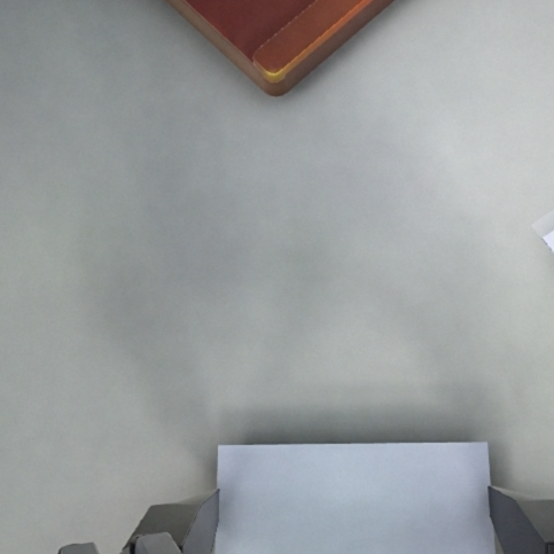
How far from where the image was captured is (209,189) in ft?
0.867

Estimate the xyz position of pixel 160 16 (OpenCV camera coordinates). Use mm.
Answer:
(-41, -91, 285)

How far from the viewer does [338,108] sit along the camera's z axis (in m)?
0.271

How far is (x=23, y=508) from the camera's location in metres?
0.237

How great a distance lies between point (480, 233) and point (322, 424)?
0.260 feet

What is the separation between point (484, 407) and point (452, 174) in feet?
0.251

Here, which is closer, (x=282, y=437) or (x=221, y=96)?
(x=282, y=437)

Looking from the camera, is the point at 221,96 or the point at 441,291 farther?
the point at 221,96

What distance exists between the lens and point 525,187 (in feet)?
0.849

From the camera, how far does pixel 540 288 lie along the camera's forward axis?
0.815ft

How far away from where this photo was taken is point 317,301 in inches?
9.89

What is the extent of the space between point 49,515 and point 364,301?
0.112 m

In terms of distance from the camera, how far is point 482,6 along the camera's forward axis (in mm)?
280

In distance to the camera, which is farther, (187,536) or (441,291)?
(441,291)

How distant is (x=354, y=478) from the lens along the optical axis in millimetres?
224

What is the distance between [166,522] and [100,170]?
0.130m

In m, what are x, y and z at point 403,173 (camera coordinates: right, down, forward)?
(0.042, -0.034, 0.263)

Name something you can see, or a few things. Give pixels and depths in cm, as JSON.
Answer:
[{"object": "white strip", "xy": [379, 535], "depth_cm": 21.9}]
